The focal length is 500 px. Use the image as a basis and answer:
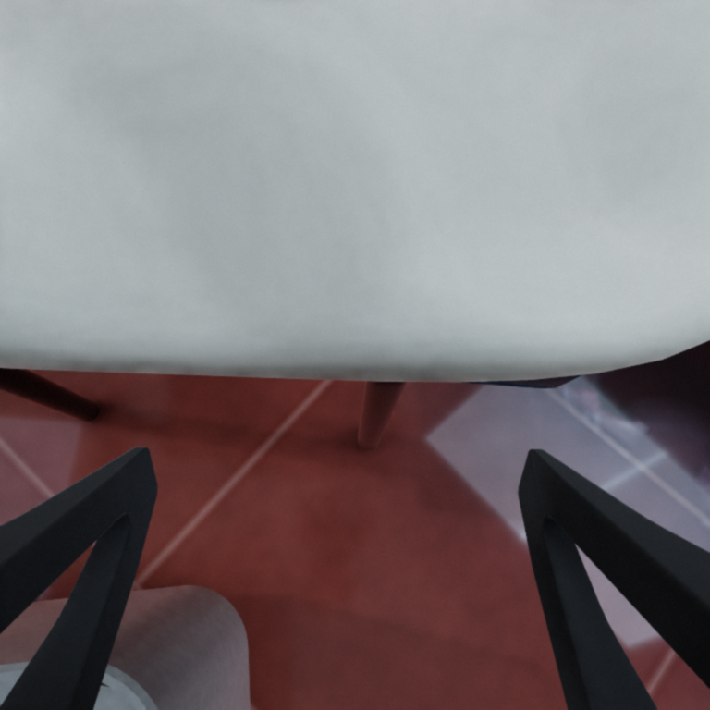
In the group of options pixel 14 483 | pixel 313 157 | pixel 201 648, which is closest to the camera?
pixel 313 157

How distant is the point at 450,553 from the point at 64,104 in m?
0.469

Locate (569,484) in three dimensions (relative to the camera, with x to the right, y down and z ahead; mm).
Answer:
(40, 24, 93)

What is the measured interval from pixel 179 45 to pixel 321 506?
43.9 cm

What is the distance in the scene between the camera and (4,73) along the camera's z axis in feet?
0.294

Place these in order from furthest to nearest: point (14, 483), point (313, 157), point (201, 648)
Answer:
point (14, 483) → point (201, 648) → point (313, 157)

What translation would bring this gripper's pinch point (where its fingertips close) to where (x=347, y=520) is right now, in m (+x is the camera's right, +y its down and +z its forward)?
(-0.004, 0.131, 0.359)

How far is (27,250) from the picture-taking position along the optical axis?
9.4 centimetres

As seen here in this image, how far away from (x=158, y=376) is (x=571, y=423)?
424mm

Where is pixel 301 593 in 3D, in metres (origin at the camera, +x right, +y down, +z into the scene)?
(-0.049, 0.219, 0.457)

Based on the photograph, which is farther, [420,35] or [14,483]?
[14,483]

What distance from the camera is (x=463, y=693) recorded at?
0.440m

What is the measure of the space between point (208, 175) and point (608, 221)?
8.1cm

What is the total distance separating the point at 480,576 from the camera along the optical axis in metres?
0.467

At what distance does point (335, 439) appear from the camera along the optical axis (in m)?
0.496

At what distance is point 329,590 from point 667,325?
42.7cm

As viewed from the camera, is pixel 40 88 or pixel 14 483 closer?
pixel 40 88

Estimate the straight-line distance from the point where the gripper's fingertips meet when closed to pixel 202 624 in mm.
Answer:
270

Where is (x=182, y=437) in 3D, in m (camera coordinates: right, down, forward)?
(-0.170, 0.081, 0.491)

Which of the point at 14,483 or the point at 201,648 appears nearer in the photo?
the point at 201,648

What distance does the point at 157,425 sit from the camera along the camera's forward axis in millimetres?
493

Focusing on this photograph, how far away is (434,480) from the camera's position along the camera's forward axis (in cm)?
48.9

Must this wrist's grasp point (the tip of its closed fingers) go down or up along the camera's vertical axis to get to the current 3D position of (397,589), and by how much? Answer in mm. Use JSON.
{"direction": "down", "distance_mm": 190}

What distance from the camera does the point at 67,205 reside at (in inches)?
3.71

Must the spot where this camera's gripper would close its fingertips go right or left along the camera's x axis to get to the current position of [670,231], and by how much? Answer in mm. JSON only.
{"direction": "right", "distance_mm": 70}

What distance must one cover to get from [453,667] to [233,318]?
46.3cm

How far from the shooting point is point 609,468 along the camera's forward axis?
1.637 feet
